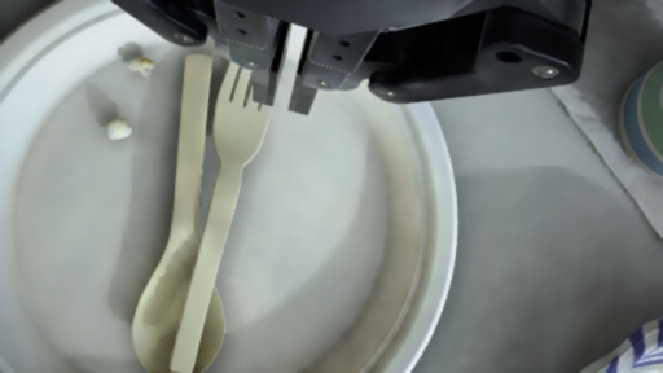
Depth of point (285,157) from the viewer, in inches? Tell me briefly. Roughly 11.7 in.
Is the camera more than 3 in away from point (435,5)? Yes.
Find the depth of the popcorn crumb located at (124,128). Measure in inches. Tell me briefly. I'd estimate 11.1 in.
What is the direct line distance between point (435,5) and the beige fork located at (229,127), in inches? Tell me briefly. Somewhere around 8.1 in.
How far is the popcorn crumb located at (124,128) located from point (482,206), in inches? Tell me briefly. 6.6 in or so.
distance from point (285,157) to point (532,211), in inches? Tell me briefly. My estimate is 4.8 in.
